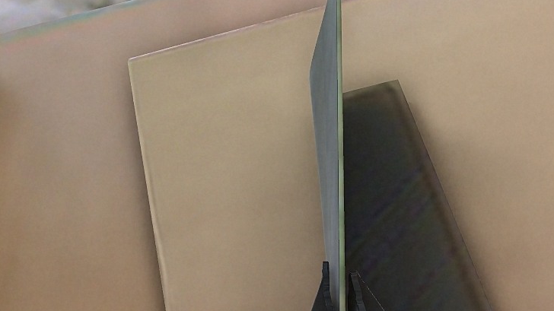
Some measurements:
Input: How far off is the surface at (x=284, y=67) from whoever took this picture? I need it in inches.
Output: It's 8.1 in away.
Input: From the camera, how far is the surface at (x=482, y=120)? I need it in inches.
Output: I'd say 7.3 in.
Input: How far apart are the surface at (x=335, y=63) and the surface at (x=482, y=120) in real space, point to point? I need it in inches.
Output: The distance is about 3.3 in.
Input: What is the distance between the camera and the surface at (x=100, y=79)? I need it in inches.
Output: Looks like 9.3 in.
